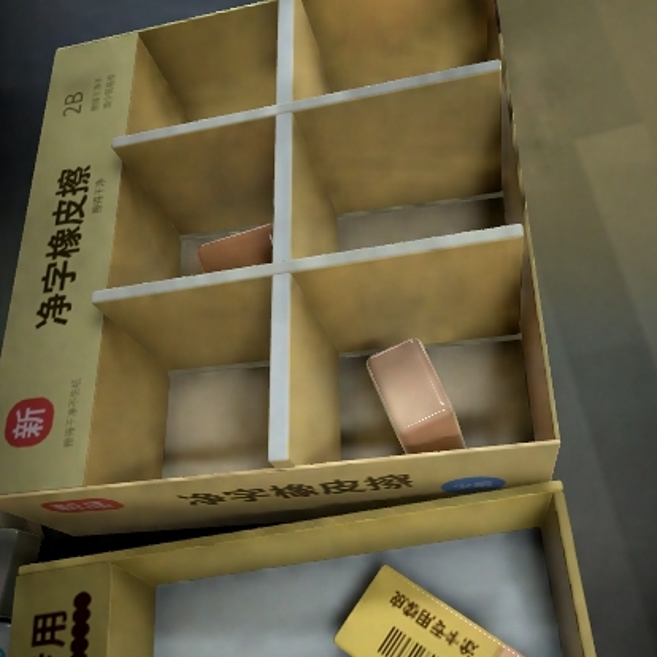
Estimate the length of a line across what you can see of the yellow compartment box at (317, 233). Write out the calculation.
Physical span ≈ 13.8 cm
Endpoints: (162, 364), (501, 80)
Apparent span = √((501 − 162)² + (364 − 80)²) = 442 px
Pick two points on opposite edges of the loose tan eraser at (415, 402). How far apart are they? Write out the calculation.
Physical span ≈ 1.6 cm
Endpoints: (387, 415), (445, 390)
Apparent span = √((445 − 387)² + (415 − 390)²) = 63 px
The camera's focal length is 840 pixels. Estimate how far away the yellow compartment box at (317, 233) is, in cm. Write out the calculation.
Depth = focal length × physical span / apparent span = 840 × 13.8 / 442 = 26.2 cm
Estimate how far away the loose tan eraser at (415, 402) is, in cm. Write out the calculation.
Depth = focal length × physical span / apparent span = 840 × 1.6 / 63 = 21.3 cm
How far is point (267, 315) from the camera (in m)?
0.248
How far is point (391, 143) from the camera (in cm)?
26.4
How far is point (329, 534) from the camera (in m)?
0.231
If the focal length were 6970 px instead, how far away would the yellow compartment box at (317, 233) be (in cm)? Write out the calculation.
Depth = focal length × physical span / apparent span = 6970 × 13.8 / 442 = 217.6 cm
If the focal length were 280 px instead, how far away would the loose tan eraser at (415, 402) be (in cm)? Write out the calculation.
Depth = focal length × physical span / apparent span = 280 × 1.6 / 63 = 7.1 cm
